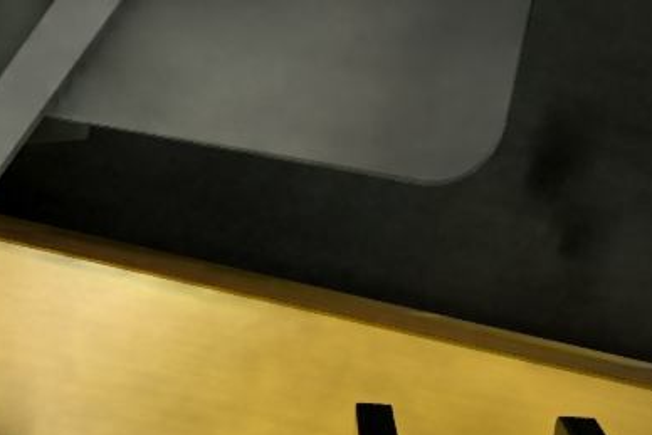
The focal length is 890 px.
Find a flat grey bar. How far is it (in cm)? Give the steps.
Location: (2, 118)
Opposite edges: (5, 69), (53, 104)
Span in pixels = sqrt((53 - 5)**2 + (104 - 69)**2) = 59 px
Physical span ~ 1.7 cm
Depth = focal length * physical span / span in pixels = 890 * 1.7 / 59 = 25.6 cm
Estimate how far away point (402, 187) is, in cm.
100.2
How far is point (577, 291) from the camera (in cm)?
101.3
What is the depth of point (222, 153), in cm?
100.8
